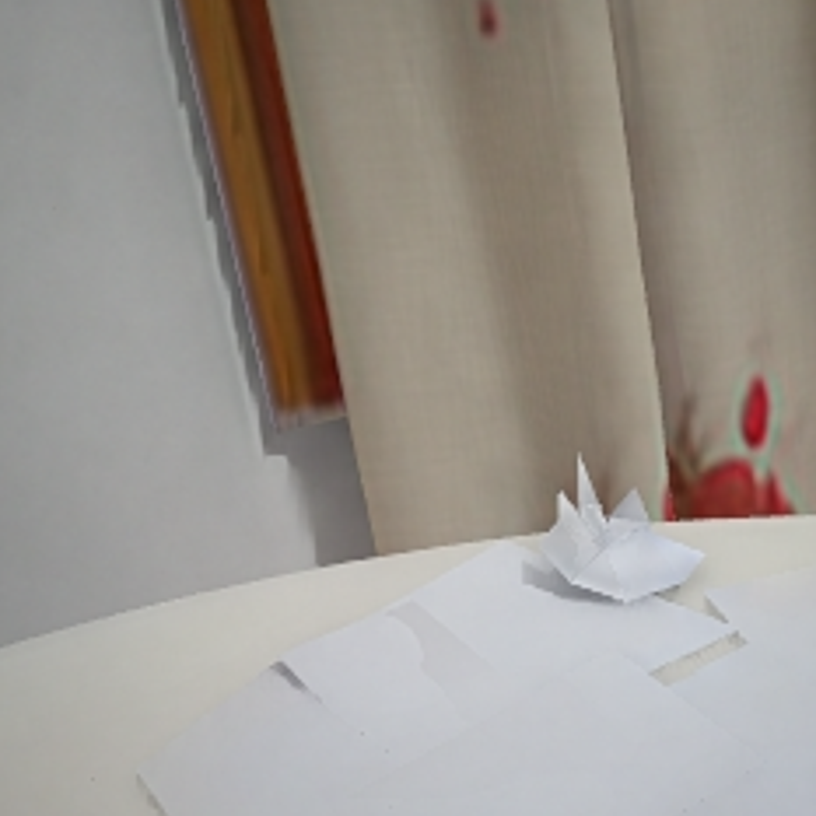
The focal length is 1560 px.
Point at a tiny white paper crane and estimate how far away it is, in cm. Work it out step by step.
Position in the image: (625, 562)
Edges: (560, 510), (679, 584)
Size in pixels = √((679 - 560)² + (584 - 510)²) = 140 px
Physical size ≈ 4.9 cm
Depth = focal length · physical size / size in pixels = 1560 · 4.9 / 140 = 54.6 cm
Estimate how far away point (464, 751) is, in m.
0.435
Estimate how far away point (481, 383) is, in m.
0.853
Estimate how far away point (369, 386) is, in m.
0.845
